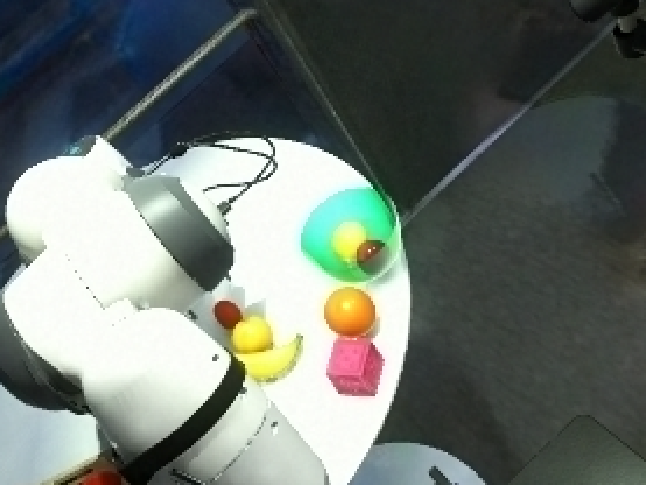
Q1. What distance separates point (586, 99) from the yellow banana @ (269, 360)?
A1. The distance separating point (586, 99) and the yellow banana @ (269, 360) is roughly 6.2 feet.

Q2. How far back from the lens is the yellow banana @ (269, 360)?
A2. Measured from the camera, the yellow banana @ (269, 360) is 4.1 feet away.

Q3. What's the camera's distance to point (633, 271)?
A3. The range from the camera to point (633, 271) is 7.7 feet.

